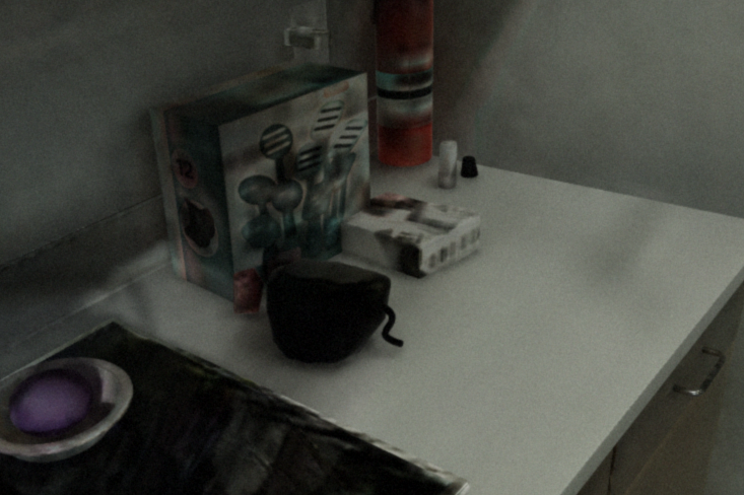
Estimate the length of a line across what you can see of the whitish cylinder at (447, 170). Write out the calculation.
Real size ~ 7.7 cm
Edge pixels: (447, 141), (447, 189)
Size in pixels = 189 - 141 = 48 px
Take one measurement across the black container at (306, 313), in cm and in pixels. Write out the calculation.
Real size ~ 13.7 cm
Edge pixels: (268, 315), (389, 290)
Size in pixels = sqrt((389 - 268)**2 + (315 - 290)**2) = 124 px
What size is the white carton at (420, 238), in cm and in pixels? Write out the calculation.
Real size ~ 18.2 cm
Edge pixels: (342, 221), (474, 250)
Size in pixels = sqrt((474 - 342)**2 + (250 - 221)**2) = 135 px
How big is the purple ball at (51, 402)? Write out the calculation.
Real size ~ 8.4 cm
Edge pixels: (12, 422), (90, 383)
Size in pixels = sqrt((90 - 12)**2 + (422 - 383)**2) = 87 px
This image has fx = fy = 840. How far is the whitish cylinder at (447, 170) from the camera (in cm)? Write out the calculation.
Depth = focal length * real size / size in pixels = 840 * 7.7 / 48 = 134.8 cm
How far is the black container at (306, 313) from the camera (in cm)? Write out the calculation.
Depth = focal length * real size / size in pixels = 840 * 13.7 / 124 = 92.8 cm
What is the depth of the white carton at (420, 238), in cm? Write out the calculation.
Depth = focal length * real size / size in pixels = 840 * 18.2 / 135 = 113.2 cm
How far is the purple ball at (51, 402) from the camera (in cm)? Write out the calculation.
Depth = focal length * real size / size in pixels = 840 * 8.4 / 87 = 81.1 cm
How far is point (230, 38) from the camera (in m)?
1.19
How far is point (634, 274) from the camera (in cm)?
105.2
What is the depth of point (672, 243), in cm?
111.2
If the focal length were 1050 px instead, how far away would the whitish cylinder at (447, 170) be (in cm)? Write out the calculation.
Depth = focal length * real size / size in pixels = 1050 * 7.7 / 48 = 168.4 cm
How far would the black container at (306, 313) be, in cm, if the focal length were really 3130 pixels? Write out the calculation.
Depth = focal length * real size / size in pixels = 3130 * 13.7 / 124 = 345.8 cm
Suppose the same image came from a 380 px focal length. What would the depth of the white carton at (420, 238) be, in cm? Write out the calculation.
Depth = focal length * real size / size in pixels = 380 * 18.2 / 135 = 51.2 cm
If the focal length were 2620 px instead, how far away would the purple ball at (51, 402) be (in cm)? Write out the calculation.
Depth = focal length * real size / size in pixels = 2620 * 8.4 / 87 = 253.0 cm
